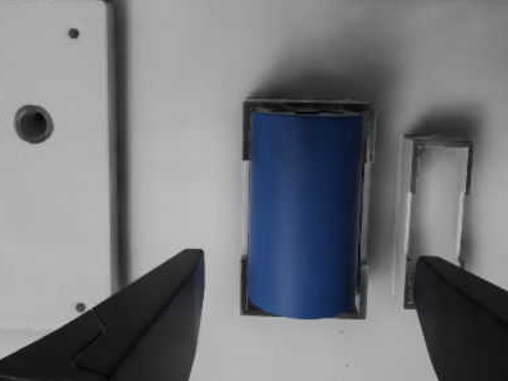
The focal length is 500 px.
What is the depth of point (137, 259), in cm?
17.2
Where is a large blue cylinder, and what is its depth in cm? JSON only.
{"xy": [312, 153], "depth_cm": 13.2}
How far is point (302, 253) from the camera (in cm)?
13.6
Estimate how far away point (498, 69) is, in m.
0.16
